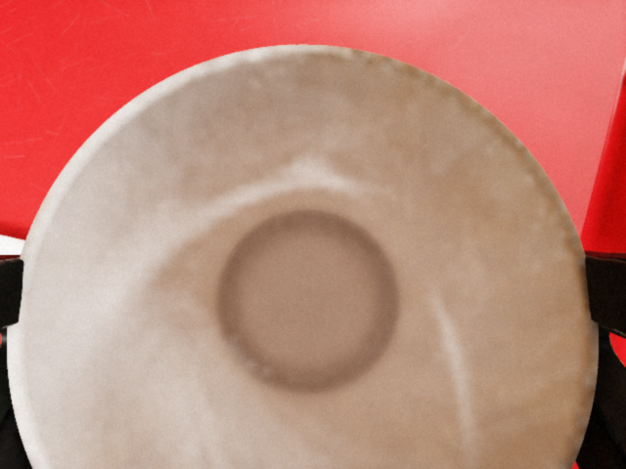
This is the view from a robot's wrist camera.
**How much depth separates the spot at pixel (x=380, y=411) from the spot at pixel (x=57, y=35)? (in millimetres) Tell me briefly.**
Looks like 52 millimeters.

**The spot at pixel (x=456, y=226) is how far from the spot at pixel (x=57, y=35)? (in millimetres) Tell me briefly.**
Roughly 151 millimeters.

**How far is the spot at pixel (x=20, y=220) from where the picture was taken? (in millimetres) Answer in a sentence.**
The camera is 154 millimeters from the spot at pixel (x=20, y=220).

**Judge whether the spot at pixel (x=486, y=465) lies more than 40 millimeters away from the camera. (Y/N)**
Y

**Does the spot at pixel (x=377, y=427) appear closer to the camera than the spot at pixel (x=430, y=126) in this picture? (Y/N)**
N

